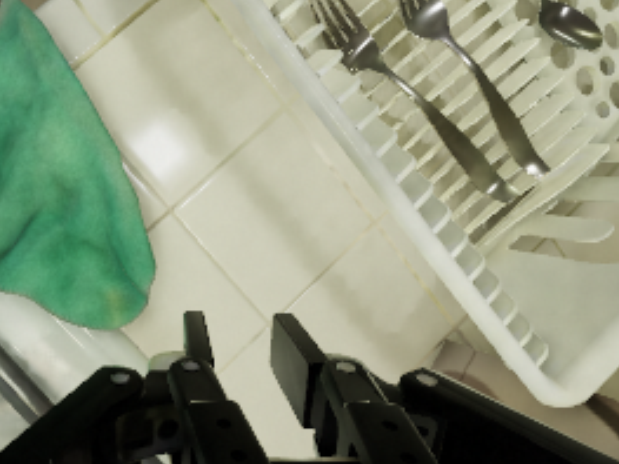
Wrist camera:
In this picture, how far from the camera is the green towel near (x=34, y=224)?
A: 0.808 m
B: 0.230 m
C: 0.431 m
B
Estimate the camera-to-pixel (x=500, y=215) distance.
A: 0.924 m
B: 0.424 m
B
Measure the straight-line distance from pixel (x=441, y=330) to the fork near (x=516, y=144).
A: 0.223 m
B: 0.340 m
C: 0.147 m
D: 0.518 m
C
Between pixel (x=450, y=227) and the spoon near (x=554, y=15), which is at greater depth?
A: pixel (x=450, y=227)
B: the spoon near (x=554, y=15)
B
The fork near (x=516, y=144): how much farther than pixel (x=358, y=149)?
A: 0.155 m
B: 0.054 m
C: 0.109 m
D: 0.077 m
A
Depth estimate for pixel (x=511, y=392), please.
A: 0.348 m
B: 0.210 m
A
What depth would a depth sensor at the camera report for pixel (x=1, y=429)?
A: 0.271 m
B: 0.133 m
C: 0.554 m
A
